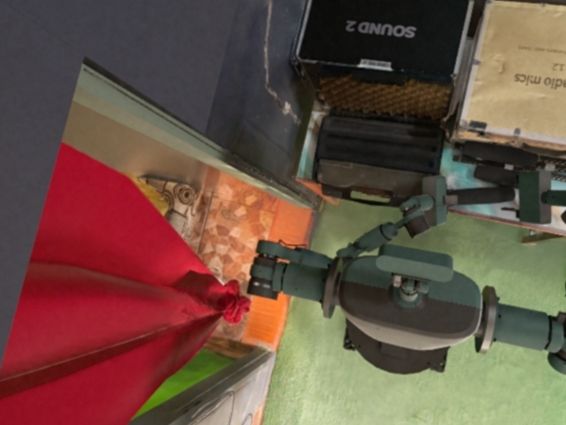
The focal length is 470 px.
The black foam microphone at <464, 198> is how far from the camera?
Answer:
1.52 metres
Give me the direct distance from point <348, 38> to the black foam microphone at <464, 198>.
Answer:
0.63 metres
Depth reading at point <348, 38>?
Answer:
1.46 metres
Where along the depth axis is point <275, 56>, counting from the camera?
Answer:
1.39 metres
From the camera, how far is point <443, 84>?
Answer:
1.34 metres
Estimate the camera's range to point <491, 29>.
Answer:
1.37 metres
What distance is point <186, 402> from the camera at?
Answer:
1.55 metres
